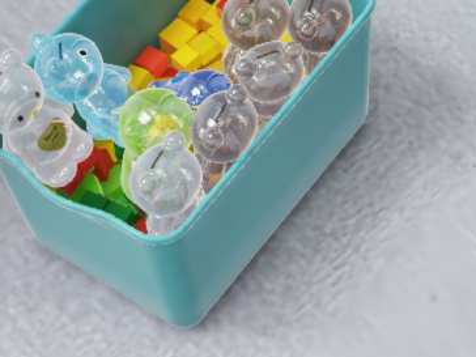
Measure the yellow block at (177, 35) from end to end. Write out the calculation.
True span ~ 4.2 cm
Edges: (164, 48), (189, 25)
Span in pixels = sqrt((189 - 164)**2 + (48 - 25)**2) = 34 px
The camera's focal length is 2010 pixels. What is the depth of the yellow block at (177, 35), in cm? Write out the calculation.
Depth = focal length * true span / span in pixels = 2010 * 4.2 / 34 = 248.3 cm
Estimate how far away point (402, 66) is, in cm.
248.6
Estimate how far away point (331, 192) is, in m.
2.393
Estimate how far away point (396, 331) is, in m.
2.288
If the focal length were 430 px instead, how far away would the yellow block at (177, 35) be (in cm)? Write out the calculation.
Depth = focal length * true span / span in pixels = 430 * 4.2 / 34 = 53.1 cm
